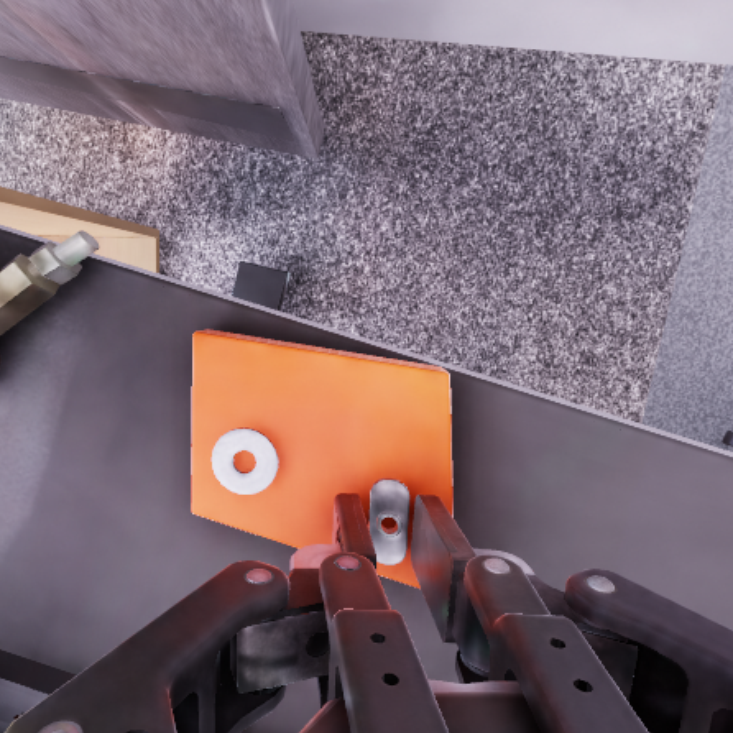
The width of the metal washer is 2 centimetres.
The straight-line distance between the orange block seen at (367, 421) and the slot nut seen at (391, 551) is 4 centimetres.
